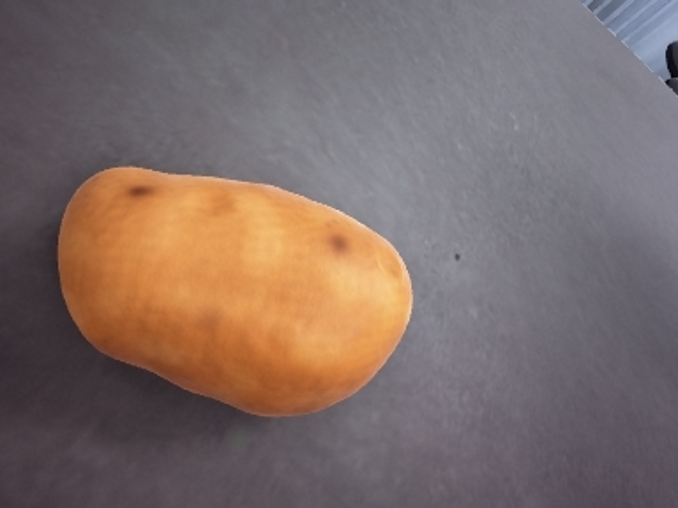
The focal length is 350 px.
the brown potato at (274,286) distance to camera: 8 centimeters.
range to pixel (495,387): 16 centimeters.
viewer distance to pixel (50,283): 11 centimeters.
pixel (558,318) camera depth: 19 centimeters.
